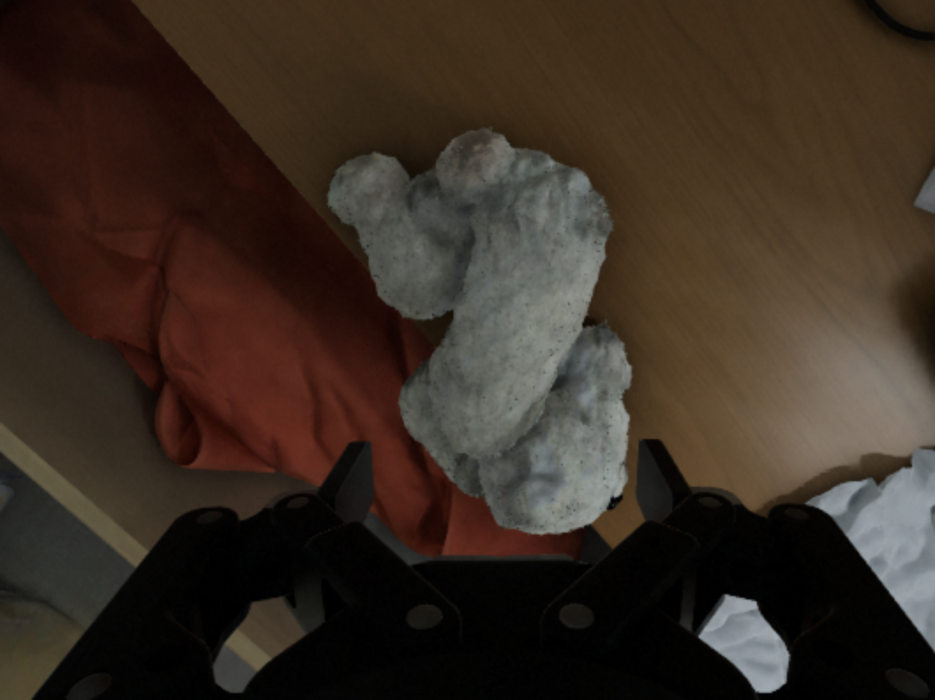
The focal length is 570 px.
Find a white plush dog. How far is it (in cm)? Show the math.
Position in the image: (542, 448)
Edges: (446, 142), (579, 526)
Span in pixels = √((579 - 446)² + (526 - 142)²) = 406 px
Actual span ≈ 16.8 cm
Distance = focal length · actual span / span in pixels = 570 · 16.8 / 406 = 23.6 cm
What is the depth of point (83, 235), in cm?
43.4
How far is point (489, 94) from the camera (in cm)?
26.0
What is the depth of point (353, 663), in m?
0.09
